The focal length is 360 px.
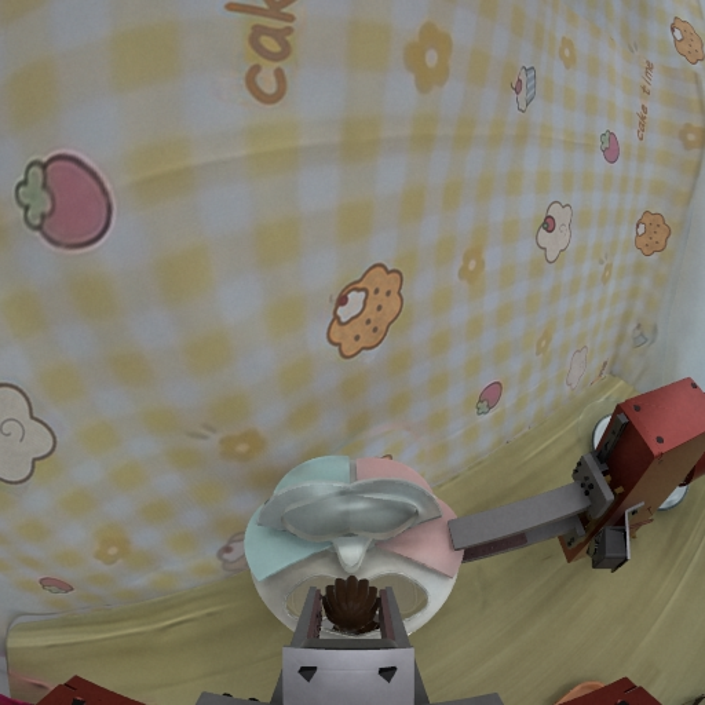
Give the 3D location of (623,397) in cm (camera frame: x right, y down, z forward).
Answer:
(47.5, 7.9, 50.2)

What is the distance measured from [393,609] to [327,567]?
0.224ft

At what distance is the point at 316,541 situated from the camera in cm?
18.4

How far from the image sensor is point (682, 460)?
0.147 meters

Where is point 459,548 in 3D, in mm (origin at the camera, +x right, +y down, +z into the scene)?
(64, 117, 186)

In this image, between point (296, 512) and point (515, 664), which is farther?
point (515, 664)

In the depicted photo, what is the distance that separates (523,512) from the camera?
0.628ft

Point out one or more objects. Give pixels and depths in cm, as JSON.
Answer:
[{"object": "round dark chocolate", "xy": [338, 603], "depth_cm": 14.1}]

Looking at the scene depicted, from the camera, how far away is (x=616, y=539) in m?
0.165

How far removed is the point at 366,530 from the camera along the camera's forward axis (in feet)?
0.640

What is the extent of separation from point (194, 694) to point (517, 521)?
1.035 feet

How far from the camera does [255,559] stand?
0.606 feet

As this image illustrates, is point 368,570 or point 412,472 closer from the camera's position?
point 368,570

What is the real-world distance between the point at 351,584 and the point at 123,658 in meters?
0.293

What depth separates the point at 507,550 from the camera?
203 millimetres

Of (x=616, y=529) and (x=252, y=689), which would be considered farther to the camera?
(x=252, y=689)

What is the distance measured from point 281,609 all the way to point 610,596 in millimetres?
349

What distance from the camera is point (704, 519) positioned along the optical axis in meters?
0.289
